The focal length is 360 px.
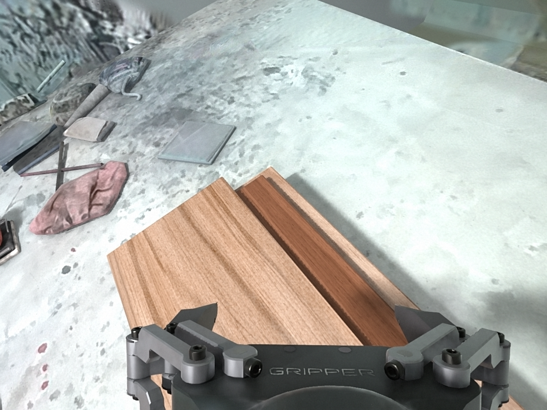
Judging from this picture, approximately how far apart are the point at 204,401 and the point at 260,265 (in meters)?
0.285

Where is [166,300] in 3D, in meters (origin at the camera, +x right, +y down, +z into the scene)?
(-0.116, 0.104, 0.391)

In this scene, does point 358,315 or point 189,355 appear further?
point 358,315

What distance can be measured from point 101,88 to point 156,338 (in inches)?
38.76

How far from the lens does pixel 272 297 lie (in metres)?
0.358

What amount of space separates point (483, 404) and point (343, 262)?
0.809 ft

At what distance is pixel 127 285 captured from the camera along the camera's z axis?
42.1 centimetres

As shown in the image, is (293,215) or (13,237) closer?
(293,215)

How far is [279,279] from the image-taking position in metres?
0.368

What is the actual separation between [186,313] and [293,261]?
22.9 cm

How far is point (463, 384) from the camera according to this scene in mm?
104

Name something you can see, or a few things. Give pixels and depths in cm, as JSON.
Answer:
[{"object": "thin crossed rods", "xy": [97, 165], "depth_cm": 75.2}, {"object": "beige block", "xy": [91, 127], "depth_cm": 84.6}, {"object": "blue-grey cloth", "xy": [128, 67], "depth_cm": 96.0}, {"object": "pink rag", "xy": [78, 197], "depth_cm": 65.6}]

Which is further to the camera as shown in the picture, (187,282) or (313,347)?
(187,282)

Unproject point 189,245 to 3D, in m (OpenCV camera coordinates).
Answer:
(-0.101, 0.048, 0.432)

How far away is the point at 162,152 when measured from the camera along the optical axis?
2.338 feet

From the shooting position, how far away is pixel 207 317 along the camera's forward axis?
0.187m

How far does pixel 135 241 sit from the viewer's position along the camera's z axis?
462 millimetres

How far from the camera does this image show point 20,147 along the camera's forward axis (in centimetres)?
79.8
